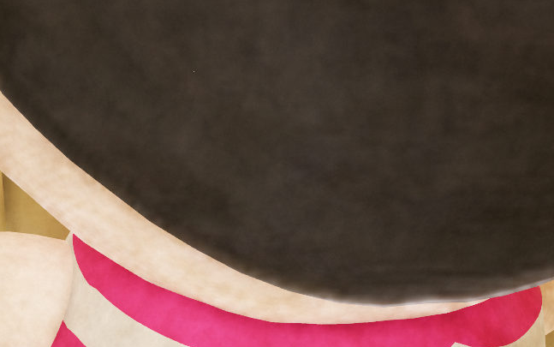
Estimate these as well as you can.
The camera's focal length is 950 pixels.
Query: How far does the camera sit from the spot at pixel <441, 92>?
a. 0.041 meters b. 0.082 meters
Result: b
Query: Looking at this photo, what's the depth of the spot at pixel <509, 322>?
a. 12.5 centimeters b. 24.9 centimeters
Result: a
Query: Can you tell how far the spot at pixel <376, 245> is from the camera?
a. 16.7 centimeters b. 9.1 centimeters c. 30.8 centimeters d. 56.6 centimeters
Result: b
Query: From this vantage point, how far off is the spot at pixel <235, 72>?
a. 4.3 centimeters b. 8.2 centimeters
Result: b
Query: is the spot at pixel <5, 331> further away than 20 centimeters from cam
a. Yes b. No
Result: b
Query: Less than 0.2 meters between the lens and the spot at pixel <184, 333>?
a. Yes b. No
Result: a
